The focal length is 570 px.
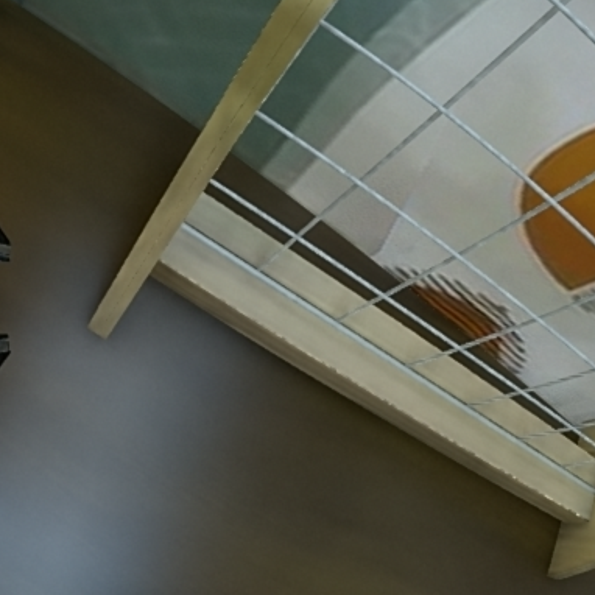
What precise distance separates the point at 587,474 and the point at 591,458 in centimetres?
1.2

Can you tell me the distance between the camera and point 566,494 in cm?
34.9

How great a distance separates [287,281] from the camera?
29.3 cm

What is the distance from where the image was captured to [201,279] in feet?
0.889

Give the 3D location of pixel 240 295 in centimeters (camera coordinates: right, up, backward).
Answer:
(-2.8, 0.1, -27.8)

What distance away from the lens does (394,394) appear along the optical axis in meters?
0.304

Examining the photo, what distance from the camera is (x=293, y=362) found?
0.991ft

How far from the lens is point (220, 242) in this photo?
28.2 cm

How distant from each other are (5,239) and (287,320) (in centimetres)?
16.3

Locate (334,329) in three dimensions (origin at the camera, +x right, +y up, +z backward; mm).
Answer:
(19, -17, -298)

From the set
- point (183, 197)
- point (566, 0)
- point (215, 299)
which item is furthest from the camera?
point (215, 299)

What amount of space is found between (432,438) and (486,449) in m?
0.037

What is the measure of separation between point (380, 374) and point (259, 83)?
19.0cm

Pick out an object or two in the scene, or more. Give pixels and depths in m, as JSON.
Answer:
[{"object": "light wooden rack stand", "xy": [172, 248], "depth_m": 0.268}]

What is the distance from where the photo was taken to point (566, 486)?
0.350m

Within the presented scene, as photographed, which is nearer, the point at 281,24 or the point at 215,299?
the point at 281,24

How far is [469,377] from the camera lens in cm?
33.4
